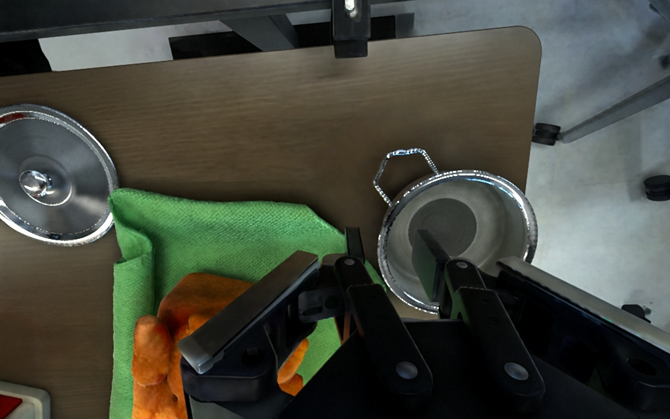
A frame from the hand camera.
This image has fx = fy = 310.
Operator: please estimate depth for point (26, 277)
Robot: 9.3 inches.
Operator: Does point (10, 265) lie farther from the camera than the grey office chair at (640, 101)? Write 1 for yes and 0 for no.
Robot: 0
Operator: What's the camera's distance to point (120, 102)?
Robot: 7.7 inches.
